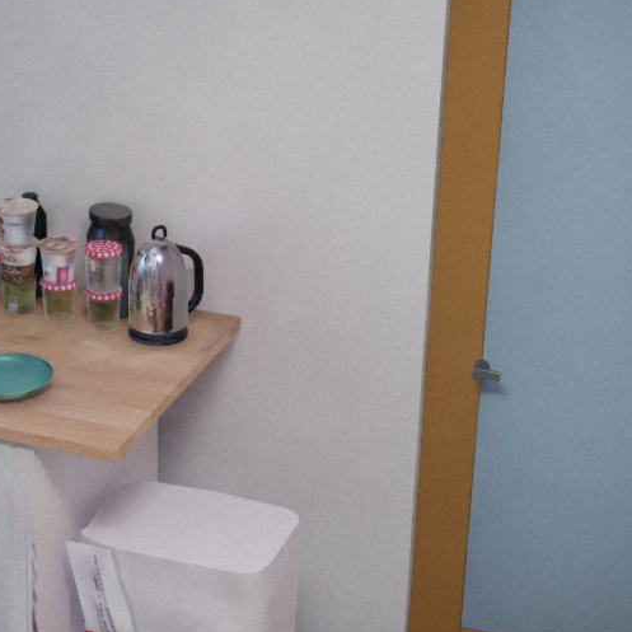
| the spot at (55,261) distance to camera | 4.04 m |
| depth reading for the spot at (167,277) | 3.96 m |
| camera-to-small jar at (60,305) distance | 4.08 m |
